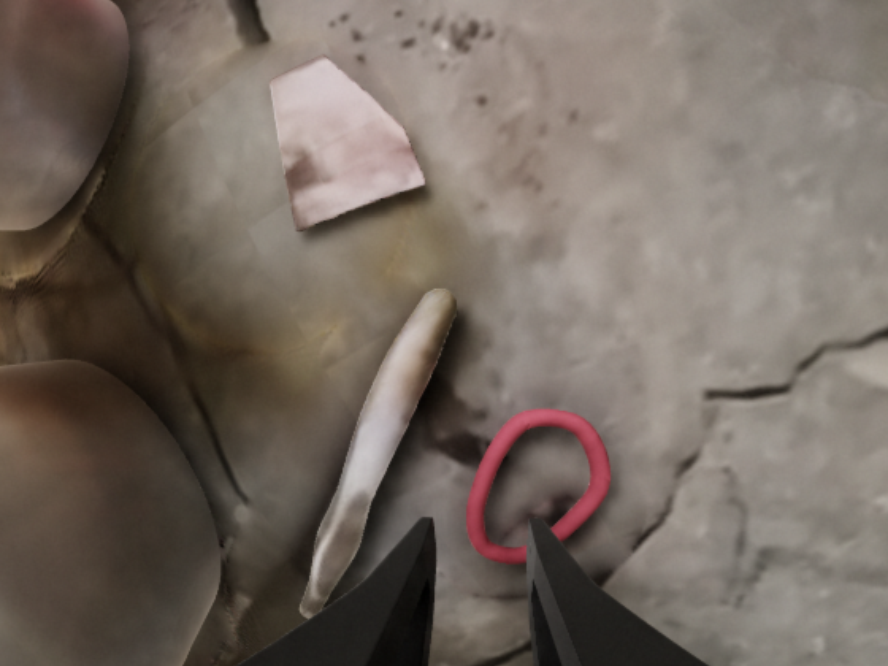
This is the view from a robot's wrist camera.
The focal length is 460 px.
> Checking: how far is the red rubber band at (476, 535) from my camera right now? Give it in mm.
118
> Give the depth of the pink shard at (367, 167) relative to the camera. Give it in mm.
110
> what is distance between the red rubber band at (476, 535) and the pink shard at (367, 167)
Give it in mm.
104
